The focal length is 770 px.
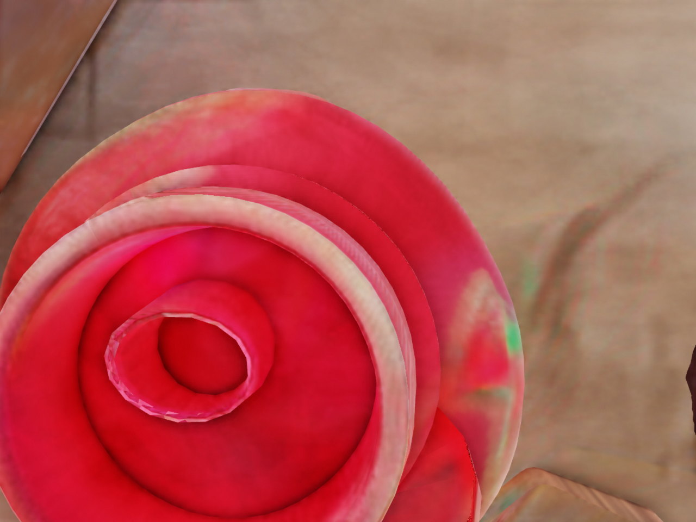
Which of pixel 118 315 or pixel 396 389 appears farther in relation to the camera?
pixel 118 315

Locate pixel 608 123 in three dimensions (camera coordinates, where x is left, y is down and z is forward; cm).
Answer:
(-9.9, -5.2, 29.4)

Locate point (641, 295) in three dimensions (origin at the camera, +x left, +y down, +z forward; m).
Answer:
(-0.113, 0.013, 0.298)

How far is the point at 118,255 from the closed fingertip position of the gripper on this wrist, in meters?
0.033

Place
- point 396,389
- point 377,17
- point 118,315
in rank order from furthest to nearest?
point 377,17
point 118,315
point 396,389

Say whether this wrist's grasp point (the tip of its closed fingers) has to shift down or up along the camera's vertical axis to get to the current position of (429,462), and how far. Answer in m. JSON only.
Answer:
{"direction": "down", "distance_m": 0.021}

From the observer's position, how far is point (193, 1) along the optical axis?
0.291m

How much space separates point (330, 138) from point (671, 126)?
0.212m

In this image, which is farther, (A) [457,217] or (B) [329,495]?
(A) [457,217]

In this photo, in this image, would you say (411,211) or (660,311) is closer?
(411,211)

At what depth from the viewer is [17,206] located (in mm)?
297

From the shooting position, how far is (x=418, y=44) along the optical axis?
11.50 inches

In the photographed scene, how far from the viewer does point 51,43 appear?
264mm

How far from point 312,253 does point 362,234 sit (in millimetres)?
24

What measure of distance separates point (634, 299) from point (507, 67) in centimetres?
10.1

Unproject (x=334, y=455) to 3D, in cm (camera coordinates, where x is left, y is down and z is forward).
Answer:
(0.2, 2.9, 11.3)

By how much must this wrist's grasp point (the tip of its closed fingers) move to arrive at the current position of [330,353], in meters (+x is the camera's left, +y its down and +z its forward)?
(-0.005, 0.004, 0.030)

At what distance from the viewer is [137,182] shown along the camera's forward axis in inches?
4.80

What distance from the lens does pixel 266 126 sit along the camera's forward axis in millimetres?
125

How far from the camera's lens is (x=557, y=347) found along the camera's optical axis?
300mm

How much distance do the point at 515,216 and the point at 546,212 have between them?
12 millimetres

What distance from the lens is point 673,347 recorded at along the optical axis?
29.9 cm

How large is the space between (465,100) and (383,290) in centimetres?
20.9

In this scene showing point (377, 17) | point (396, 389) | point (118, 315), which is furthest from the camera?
point (377, 17)

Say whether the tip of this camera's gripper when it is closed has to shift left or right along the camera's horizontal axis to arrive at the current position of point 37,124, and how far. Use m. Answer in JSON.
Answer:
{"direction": "left", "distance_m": 0.109}

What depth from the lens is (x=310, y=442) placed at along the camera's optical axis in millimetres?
113

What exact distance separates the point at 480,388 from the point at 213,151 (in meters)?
0.057
